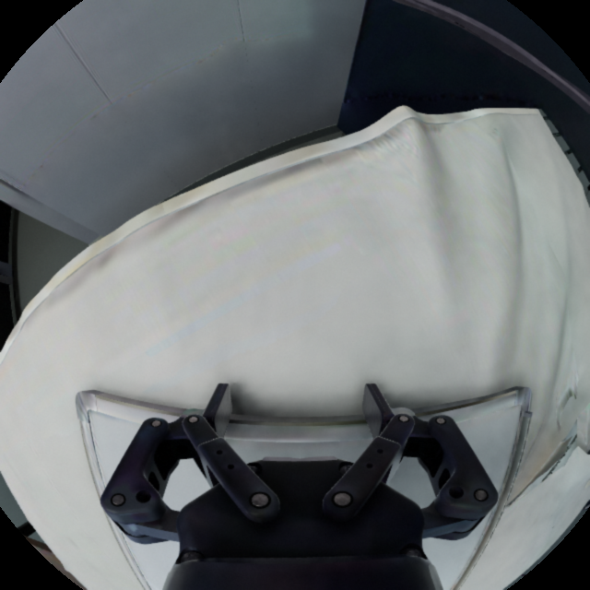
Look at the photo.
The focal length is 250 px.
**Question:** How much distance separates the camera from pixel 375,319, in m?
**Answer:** 0.163 m

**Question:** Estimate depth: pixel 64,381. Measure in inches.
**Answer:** 6.0 in

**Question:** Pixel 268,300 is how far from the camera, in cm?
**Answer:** 16.4 cm

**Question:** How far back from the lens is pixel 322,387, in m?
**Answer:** 0.157 m

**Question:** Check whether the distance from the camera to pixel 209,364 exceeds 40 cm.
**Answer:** no

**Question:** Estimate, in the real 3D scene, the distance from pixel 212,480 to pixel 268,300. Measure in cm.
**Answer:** 11.3 cm

